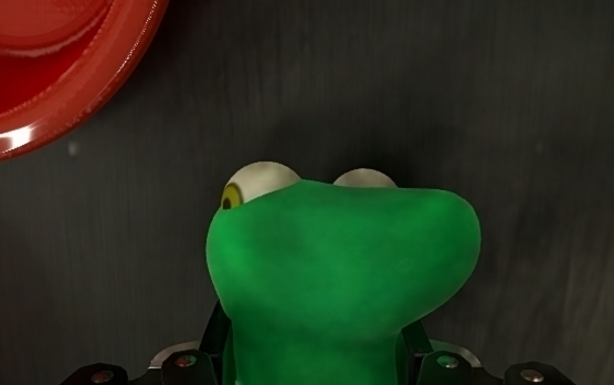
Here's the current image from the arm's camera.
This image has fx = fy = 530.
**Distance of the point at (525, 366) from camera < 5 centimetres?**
no

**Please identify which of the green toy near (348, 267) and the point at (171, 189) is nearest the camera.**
the green toy near (348, 267)

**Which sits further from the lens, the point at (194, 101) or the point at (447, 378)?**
the point at (194, 101)

